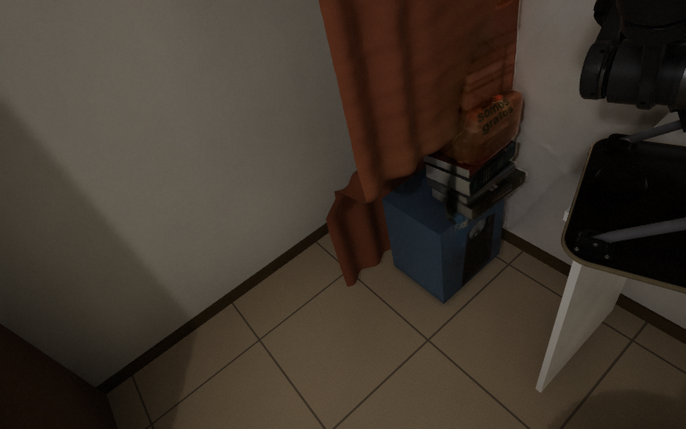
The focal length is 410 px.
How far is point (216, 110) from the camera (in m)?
1.312
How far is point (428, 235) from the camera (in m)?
1.329
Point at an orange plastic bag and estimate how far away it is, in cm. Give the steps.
Pixel: (481, 132)
Edge pixels: (460, 161), (520, 92)
Apparent size = √((520 − 460)² + (161 − 92)²) = 91 px
True size ≈ 25.5 cm
Distance from the camera = focal length × true size / apparent size = 410 × 25.5 / 91 = 114.9 cm
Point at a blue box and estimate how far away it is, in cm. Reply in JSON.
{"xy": [459, 246], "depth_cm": 138.8}
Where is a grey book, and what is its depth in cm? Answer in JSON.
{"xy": [436, 185], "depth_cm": 134.7}
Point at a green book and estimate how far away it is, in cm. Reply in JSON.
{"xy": [451, 180], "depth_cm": 128.3}
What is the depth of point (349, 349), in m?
1.482
